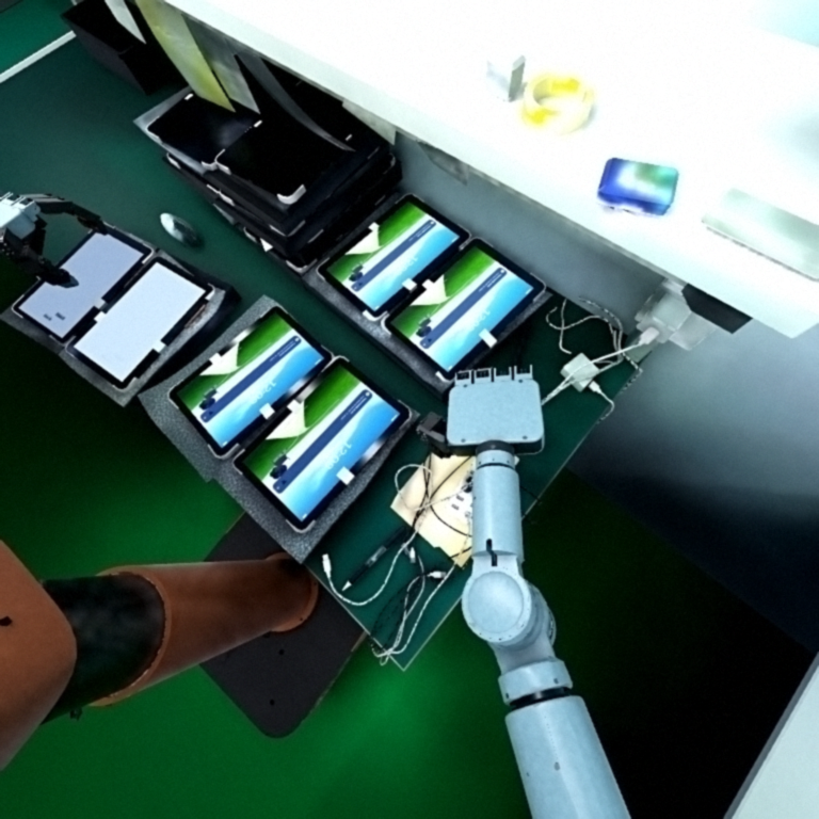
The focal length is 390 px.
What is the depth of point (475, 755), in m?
1.101
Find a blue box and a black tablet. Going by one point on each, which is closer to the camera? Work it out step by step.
Blue box: pixel (631, 175), depth ≈ 26.4 cm
Black tablet: pixel (336, 402), depth ≈ 62.3 cm
Comparison: 26.4 < 62.3
Closer: blue box
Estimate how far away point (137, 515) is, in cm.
141.4
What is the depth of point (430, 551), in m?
0.591
